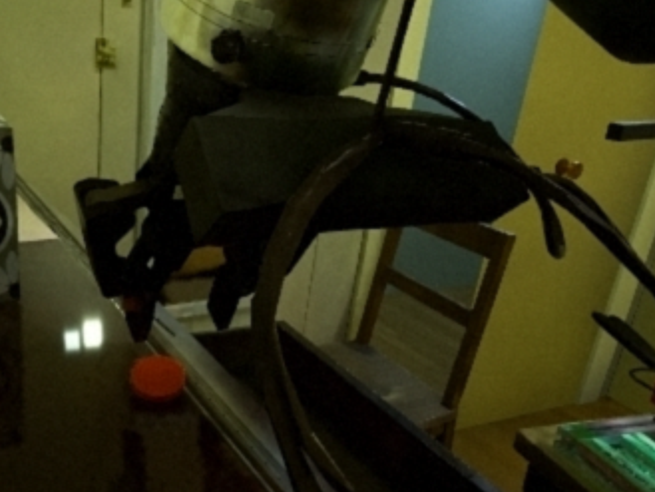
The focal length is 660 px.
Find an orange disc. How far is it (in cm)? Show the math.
Pixel: (168, 375)
Endpoints: (131, 378), (185, 378)
Apparent size = 185 - 131 = 54 px
Physical size ≈ 3.1 cm
Distance = focal length × physical size / apparent size = 660 × 3.1 / 54 = 37.9 cm
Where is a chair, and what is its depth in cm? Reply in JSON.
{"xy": [433, 415], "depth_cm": 153.6}
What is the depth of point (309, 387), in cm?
110.7
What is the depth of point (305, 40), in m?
0.24
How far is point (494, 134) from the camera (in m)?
0.27
